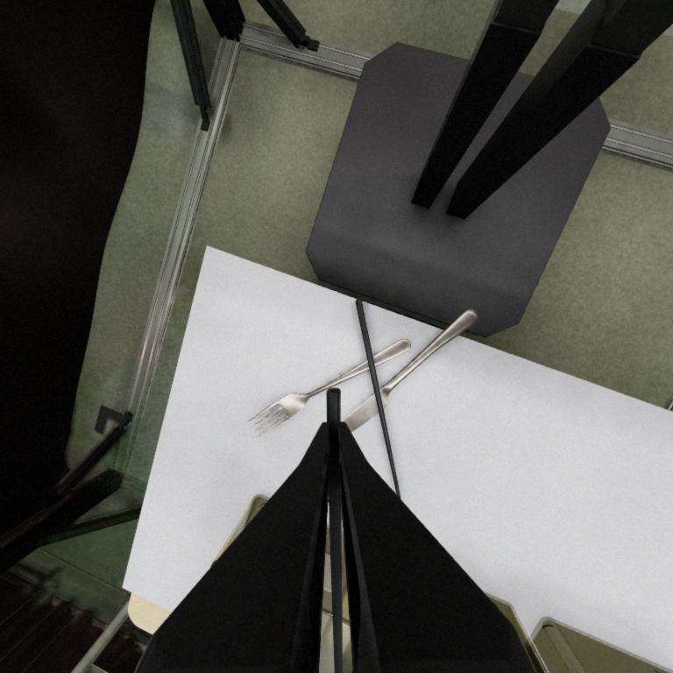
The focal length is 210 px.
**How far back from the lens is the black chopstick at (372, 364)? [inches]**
8.7

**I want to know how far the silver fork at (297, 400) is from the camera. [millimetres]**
247

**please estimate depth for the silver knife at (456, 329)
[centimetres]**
21.4

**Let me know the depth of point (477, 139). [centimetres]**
52.8

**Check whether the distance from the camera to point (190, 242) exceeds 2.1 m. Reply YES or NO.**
NO

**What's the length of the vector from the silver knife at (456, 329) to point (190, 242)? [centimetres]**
107.4

